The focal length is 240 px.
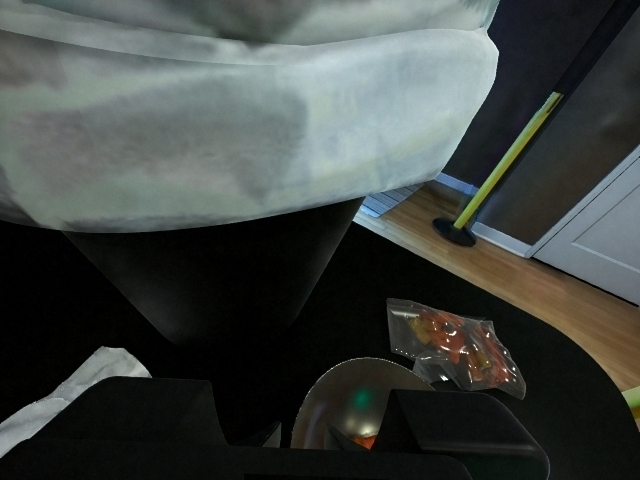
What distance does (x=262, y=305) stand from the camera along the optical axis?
0.162 metres

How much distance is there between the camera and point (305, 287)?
0.185 metres

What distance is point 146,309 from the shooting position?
160 mm

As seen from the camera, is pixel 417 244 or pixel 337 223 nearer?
pixel 337 223

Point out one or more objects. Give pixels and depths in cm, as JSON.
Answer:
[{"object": "clear candy packaging", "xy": [440, 339], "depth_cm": 25.6}]

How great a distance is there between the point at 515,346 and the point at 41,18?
0.421 m

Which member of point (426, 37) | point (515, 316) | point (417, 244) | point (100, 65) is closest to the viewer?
point (100, 65)

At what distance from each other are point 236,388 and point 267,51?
0.772ft

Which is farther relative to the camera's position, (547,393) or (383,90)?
(547,393)

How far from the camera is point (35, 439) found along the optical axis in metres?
0.030

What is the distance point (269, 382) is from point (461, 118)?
0.233m

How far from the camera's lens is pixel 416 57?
0.197 feet

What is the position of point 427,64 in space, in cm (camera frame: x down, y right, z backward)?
(-4.6, 2.8, -6.3)

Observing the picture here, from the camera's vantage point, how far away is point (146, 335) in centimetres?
22.2

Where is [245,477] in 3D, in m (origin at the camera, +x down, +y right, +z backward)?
(0.028, -0.009, -0.028)

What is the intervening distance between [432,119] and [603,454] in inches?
14.27

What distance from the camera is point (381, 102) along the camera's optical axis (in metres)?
0.062

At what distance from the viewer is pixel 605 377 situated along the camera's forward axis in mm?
288
